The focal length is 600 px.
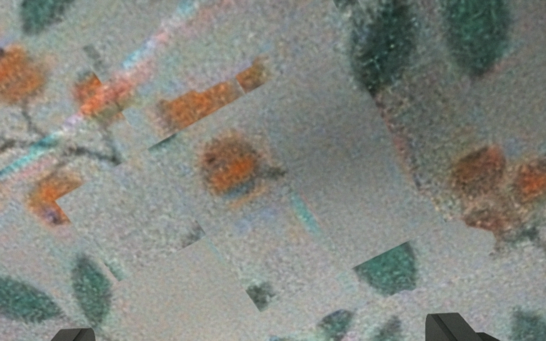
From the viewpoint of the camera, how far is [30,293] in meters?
0.23

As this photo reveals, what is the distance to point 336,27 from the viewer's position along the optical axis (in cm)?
19.7

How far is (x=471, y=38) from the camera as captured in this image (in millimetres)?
200

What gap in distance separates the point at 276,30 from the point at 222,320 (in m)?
0.12

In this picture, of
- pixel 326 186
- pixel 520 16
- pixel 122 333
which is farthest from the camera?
pixel 122 333

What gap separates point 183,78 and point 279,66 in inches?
1.27

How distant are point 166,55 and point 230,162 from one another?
0.04 metres

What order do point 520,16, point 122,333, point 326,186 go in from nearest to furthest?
point 520,16 < point 326,186 < point 122,333

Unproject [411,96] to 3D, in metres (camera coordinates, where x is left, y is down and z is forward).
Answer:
(-0.047, -0.025, 0.207)

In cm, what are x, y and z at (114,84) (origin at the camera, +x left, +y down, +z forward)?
(5.3, -2.9, 20.2)

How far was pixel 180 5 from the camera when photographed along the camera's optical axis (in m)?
0.19

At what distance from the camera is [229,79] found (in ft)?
0.66

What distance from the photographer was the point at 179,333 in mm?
242

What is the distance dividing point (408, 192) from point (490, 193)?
3.0 cm

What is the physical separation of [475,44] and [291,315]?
0.12m

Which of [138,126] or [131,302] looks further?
[131,302]

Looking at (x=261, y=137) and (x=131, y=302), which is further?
(x=131, y=302)

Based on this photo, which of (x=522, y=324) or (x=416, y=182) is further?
(x=522, y=324)

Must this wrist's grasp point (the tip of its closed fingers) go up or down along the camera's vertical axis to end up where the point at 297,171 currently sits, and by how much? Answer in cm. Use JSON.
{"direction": "up", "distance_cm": 4.4}

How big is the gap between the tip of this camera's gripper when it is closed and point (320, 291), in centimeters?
9.1

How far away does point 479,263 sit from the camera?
0.767ft

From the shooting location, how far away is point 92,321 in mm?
239

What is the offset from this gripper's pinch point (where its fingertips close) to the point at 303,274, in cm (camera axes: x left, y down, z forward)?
(-1.4, -0.4, 8.5)

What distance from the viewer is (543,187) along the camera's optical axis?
0.727 ft

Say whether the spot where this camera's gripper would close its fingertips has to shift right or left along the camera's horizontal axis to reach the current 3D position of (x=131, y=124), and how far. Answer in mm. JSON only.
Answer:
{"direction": "left", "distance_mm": 46}

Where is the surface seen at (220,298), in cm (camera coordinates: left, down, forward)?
(2.1, 5.0, 23.6)

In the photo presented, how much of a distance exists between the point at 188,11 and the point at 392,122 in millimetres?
79
